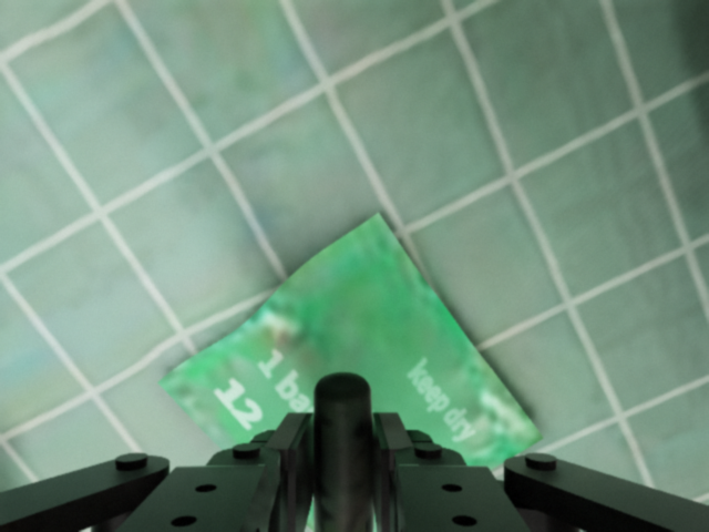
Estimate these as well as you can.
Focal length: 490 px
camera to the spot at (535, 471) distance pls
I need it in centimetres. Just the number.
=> 7.9
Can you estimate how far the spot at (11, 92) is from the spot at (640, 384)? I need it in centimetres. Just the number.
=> 21.4
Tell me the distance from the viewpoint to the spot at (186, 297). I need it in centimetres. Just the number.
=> 15.5
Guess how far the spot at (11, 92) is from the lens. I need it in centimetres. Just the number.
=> 13.7
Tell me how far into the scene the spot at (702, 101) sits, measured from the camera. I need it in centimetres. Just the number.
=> 14.0
